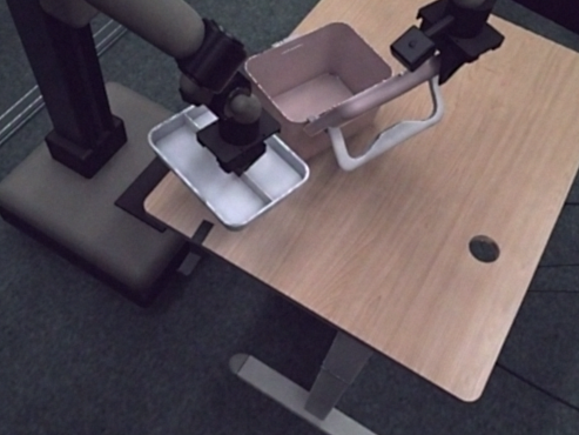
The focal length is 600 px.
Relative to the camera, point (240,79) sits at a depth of six hundred eighty-six millimetres.
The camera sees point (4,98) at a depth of one thousand eight hundred thirty-seven millimetres.
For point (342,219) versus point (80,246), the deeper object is point (80,246).
